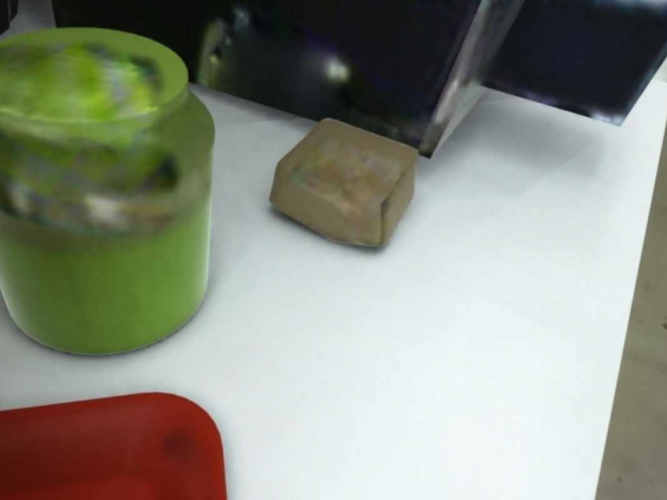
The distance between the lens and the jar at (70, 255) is 236 mm.
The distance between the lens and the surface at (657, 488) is 1306 mm.
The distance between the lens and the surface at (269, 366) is 291 mm.
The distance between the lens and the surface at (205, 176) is 259 mm.
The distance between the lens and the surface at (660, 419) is 1446 mm.
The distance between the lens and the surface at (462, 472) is 262 mm.
